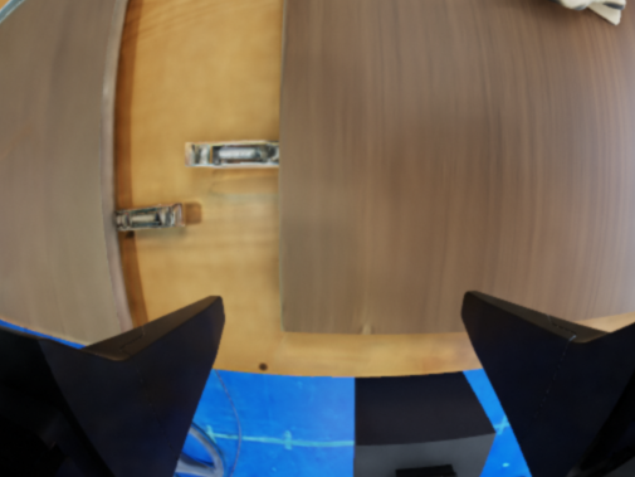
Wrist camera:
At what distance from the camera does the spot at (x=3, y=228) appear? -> About 9.2in from the camera.
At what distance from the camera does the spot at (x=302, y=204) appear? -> About 7.3in from the camera.
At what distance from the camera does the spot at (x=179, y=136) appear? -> About 8.7in from the camera.
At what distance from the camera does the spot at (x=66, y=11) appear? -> About 7.4in from the camera.
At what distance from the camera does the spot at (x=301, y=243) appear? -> About 7.5in from the camera.
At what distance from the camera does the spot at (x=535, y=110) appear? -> About 6.5in from the camera.
